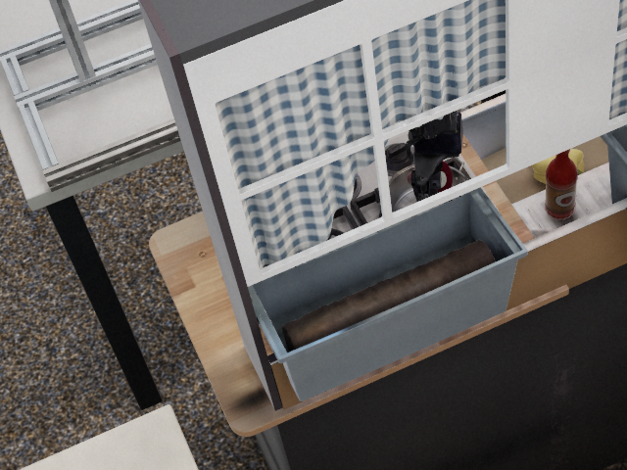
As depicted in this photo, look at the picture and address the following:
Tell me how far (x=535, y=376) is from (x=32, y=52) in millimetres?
728

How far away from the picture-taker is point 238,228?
1.112 meters

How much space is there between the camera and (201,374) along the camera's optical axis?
79.32 inches

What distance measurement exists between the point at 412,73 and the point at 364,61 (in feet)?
0.213

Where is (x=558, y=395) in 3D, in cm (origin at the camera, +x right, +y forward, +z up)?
(29.8, 160.3, -19.5)

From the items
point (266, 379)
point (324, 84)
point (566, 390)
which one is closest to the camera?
point (324, 84)

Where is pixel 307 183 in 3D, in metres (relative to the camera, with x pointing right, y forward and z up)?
(-0.005, 1.127, 0.044)

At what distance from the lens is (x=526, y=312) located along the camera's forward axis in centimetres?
140.1

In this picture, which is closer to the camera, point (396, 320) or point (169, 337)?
point (396, 320)

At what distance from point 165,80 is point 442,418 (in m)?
0.643

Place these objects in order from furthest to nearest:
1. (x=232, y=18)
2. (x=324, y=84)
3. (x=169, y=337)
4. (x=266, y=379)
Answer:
1. (x=169, y=337)
2. (x=266, y=379)
3. (x=324, y=84)
4. (x=232, y=18)

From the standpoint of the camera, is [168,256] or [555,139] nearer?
[555,139]

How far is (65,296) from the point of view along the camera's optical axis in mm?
2133

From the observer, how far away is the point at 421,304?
1.238 metres

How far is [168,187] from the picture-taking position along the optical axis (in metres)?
2.241

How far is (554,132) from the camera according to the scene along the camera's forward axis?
1.197 meters

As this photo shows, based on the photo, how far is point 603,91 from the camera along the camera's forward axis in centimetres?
118.2

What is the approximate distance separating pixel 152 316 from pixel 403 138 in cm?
70.3

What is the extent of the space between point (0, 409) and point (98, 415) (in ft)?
0.514

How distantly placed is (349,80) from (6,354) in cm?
118.6

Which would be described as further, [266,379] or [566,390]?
[566,390]

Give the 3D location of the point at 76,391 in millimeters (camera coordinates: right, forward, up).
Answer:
(-363, 2024, -240)

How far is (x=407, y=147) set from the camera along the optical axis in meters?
1.298
